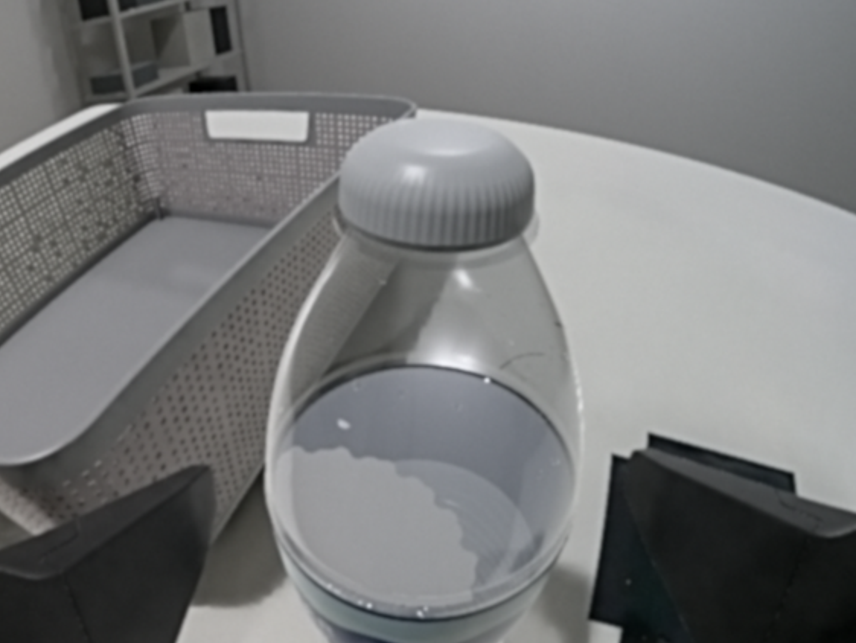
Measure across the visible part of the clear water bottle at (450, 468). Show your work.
Real span ~ 5.3 cm
Opposite edges: (266, 461), (581, 473)
Apparent span = sqrt((581 - 266)**2 + (473 - 461)**2) = 315 px
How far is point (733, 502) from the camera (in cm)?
6.9
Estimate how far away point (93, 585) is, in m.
0.06
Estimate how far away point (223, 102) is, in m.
0.41
